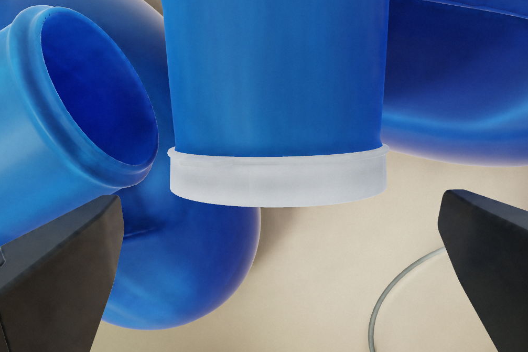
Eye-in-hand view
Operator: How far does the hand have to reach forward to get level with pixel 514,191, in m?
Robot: 0.138 m
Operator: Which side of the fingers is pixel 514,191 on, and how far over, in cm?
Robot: 14.6 cm right
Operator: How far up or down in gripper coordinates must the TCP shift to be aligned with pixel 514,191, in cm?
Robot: 6.0 cm down
